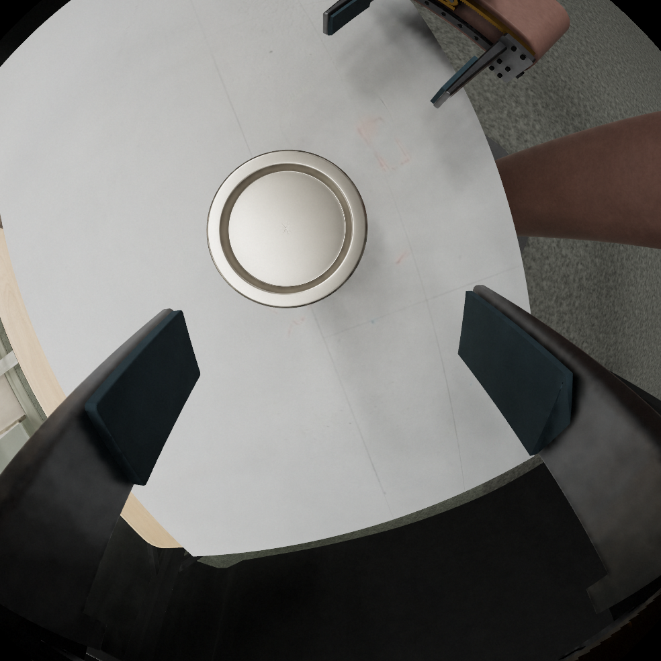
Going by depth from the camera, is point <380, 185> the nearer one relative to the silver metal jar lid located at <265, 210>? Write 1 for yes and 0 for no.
0
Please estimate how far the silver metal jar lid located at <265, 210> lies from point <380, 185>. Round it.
13 centimeters
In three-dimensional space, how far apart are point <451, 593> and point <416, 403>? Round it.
86 centimeters
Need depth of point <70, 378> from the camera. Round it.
24 centimeters
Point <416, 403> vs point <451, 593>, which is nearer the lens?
point <416, 403>
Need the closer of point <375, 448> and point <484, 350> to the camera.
point <484, 350>
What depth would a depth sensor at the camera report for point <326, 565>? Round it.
88 centimeters
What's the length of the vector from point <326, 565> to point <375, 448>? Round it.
96 centimeters
